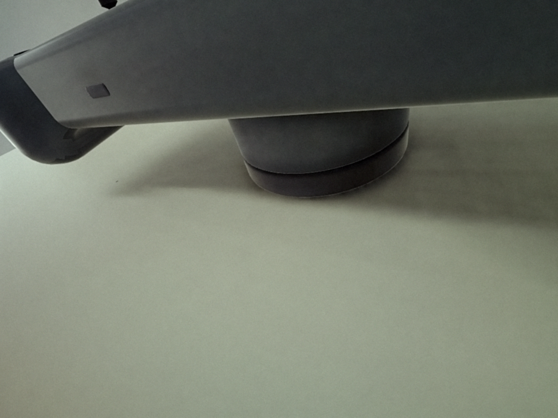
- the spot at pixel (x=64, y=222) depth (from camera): 12.2 centimeters
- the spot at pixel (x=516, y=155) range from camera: 7.7 centimeters
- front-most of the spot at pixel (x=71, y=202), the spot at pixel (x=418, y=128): the spot at pixel (x=418, y=128)
